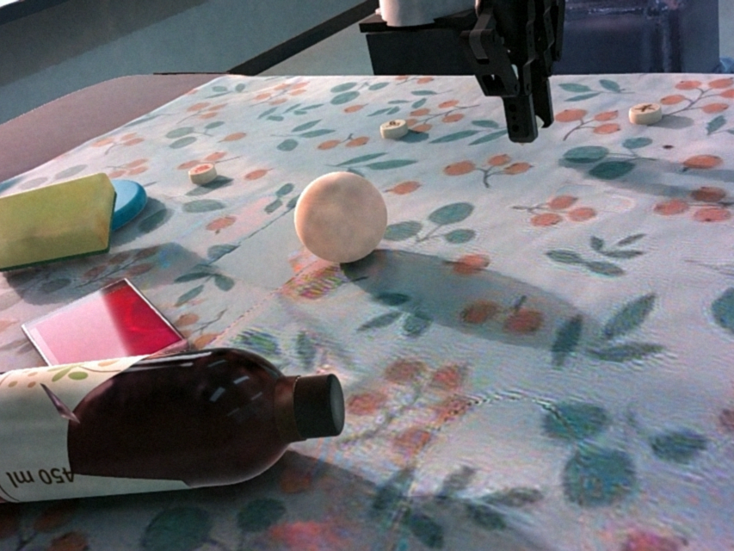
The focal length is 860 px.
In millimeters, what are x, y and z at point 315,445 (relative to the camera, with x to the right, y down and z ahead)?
(-25, 83, 423)

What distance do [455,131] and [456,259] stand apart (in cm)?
24.1

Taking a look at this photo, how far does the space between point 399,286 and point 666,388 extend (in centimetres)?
19.0

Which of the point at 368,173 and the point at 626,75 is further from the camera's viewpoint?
the point at 626,75

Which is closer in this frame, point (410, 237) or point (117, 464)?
point (117, 464)

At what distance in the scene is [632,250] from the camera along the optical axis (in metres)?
0.526

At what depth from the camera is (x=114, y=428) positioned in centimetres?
38.6

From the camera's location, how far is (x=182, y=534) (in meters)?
0.385

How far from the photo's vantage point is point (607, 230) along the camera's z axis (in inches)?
21.83

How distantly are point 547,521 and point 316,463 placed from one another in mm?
116

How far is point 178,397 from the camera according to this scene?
0.382 m

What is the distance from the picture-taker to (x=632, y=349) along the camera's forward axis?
0.440 m

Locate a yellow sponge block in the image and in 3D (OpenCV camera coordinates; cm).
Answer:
[86, 231], at (-22.0, -3.5, 67.5)

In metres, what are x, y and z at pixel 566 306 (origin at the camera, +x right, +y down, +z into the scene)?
(0.113, 0.017, 0.487)

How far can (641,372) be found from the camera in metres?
0.422

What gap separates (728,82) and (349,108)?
0.366 metres

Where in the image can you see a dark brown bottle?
[91, 427]

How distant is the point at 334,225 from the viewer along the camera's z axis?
1.820ft

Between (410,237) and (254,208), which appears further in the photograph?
(254,208)
